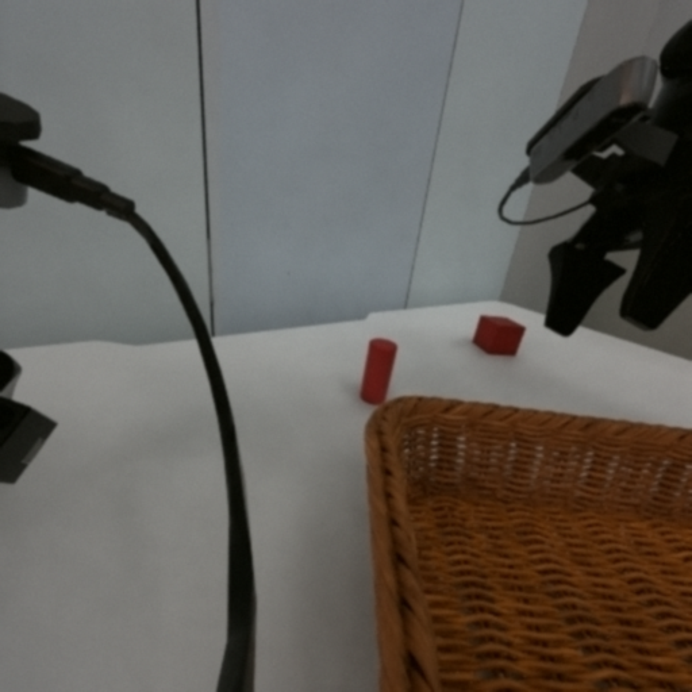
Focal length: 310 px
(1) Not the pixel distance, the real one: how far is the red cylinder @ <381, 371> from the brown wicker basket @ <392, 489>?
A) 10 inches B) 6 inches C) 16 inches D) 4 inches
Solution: B
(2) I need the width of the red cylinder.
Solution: 1 inch.
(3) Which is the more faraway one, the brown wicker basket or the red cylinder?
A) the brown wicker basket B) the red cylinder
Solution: B
